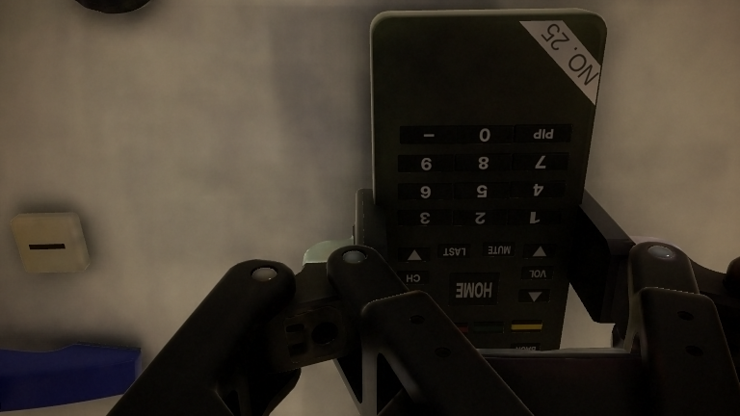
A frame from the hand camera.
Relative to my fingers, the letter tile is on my left.
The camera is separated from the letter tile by 18.2 centimetres.
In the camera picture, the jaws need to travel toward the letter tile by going down.
